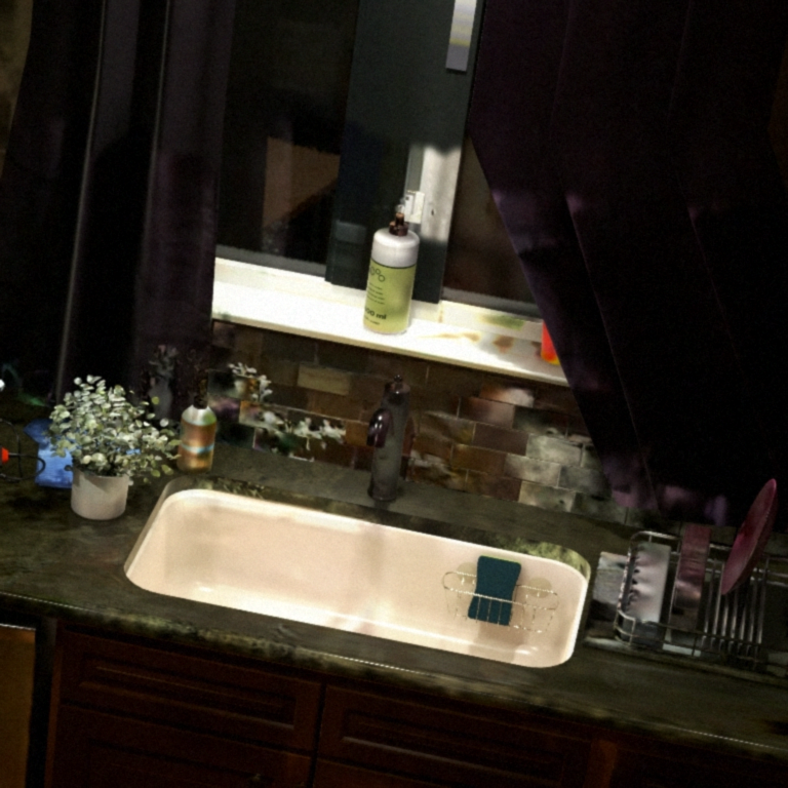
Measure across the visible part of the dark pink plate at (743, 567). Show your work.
Real size ≈ 20.0 cm
Endpoints: (727, 594), (776, 484)
Size in pixels = √((776 − 727)² + (594 − 484)²) = 120 px
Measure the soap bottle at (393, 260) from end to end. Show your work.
Real size ≈ 22.5 cm
Endpoints: (383, 334), (400, 212)
Size in pixels = √((400 − 383)² + (334 − 212)²) = 123 px
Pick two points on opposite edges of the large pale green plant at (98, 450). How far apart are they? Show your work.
Real size ≈ 18.0 cm
Endpoints: (54, 410), (133, 481)
Size in pixels = √((133 − 54)² + (481 − 410)²) = 106 px
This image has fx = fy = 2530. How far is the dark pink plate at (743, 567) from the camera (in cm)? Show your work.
Depth = focal length × real size / size in pixels = 2530 × 20.0 / 120 = 421.7 cm
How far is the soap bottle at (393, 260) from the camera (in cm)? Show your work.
Depth = focal length × real size / size in pixels = 2530 × 22.5 / 123 = 462.8 cm
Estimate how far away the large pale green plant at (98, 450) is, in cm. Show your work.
Depth = focal length × real size / size in pixels = 2530 × 18.0 / 106 = 429.6 cm
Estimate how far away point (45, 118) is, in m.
4.385
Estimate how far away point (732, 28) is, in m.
4.087
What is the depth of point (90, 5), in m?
4.314
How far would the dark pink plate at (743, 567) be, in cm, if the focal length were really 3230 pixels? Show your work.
Depth = focal length × real size / size in pixels = 3230 × 20.0 / 120 = 538.3 cm
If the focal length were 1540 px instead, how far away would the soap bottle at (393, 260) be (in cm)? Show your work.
Depth = focal length × real size / size in pixels = 1540 × 22.5 / 123 = 281.7 cm
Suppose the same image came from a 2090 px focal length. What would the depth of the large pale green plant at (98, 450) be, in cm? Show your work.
Depth = focal length × real size / size in pixels = 2090 × 18.0 / 106 = 354.9 cm
